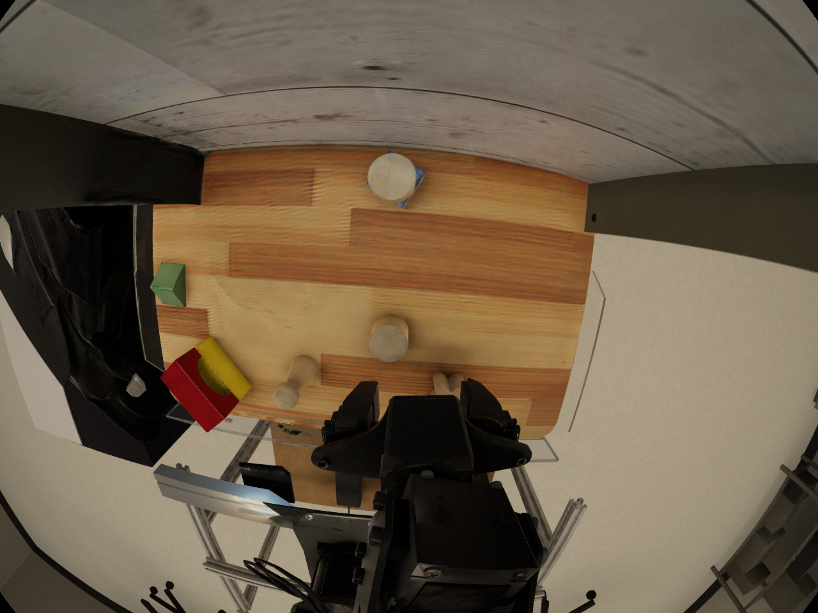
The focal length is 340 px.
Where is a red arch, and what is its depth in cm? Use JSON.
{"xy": [194, 396], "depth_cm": 22.8}
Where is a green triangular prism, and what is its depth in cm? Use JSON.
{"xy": [168, 278], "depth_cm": 25.2}
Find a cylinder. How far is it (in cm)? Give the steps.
Position in the image: (386, 184)
Edge pixels: (367, 178), (416, 178)
Size in the image = 416 - 367 = 49 px
True size ≈ 2.9 cm
Depth = focal length · true size / size in the image = 340 · 2.9 / 49 = 20.1 cm
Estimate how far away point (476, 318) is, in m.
0.274
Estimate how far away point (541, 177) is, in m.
0.245
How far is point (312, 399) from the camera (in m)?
0.293
